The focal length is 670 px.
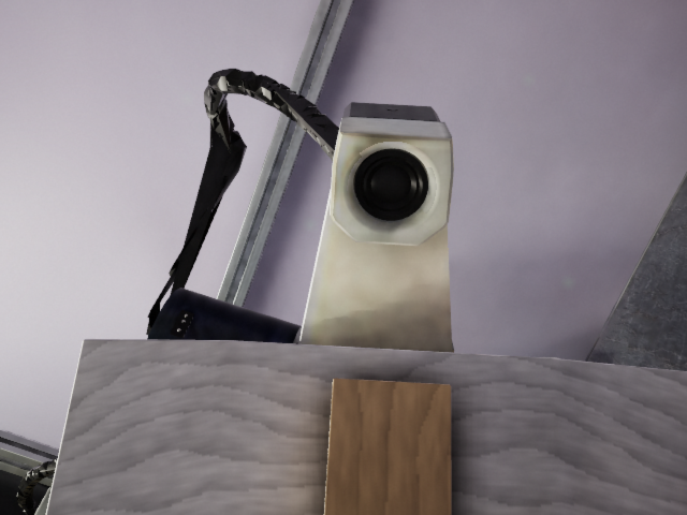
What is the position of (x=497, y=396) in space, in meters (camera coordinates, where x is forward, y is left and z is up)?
(0.121, -0.028, -0.025)

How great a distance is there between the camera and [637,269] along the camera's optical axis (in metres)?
0.678

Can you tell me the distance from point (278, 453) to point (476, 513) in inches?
1.39

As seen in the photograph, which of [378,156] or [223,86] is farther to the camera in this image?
[223,86]

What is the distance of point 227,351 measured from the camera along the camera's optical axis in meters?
0.125

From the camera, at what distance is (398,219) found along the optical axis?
18.9 cm

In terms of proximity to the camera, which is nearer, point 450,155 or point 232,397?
point 232,397

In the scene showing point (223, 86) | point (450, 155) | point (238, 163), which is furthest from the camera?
point (238, 163)

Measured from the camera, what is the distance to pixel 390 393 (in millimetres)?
112

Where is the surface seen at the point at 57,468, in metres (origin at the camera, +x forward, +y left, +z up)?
(0.121, 0.052, -0.038)

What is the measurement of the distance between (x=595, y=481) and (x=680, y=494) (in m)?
0.016

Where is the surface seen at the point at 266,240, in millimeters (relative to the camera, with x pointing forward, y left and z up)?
(735, 84, 18)

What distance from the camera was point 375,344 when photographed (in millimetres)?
221

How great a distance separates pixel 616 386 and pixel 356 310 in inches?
4.06

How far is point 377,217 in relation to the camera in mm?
189

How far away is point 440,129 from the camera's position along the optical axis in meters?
0.186

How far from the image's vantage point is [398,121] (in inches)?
7.57

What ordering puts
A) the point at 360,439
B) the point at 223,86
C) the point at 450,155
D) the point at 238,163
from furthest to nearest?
the point at 238,163, the point at 223,86, the point at 450,155, the point at 360,439

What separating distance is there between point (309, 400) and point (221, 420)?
0.016 meters

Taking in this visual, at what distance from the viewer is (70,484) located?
0.120 m

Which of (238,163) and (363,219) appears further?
(238,163)

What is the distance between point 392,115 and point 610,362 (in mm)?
547

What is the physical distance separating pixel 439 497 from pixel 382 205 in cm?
9.8
